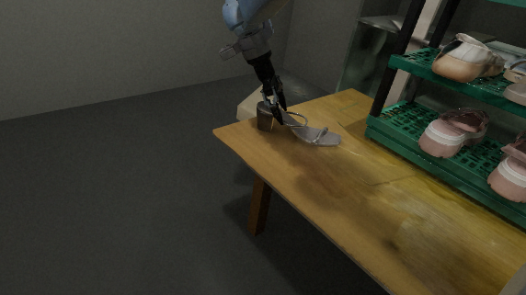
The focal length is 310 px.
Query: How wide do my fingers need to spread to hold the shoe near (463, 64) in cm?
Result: 10.1
